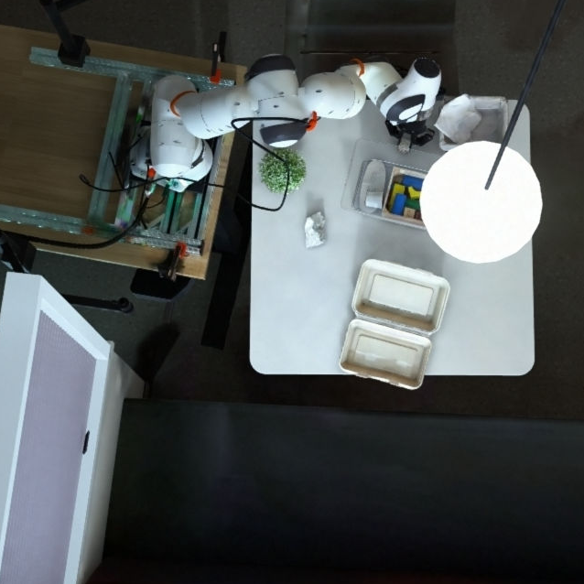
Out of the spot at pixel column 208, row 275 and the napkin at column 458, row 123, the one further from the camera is the spot at pixel column 208, row 275.
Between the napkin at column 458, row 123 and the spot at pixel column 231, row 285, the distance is 1.01 m.
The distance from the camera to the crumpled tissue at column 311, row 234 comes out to 4.03 m.
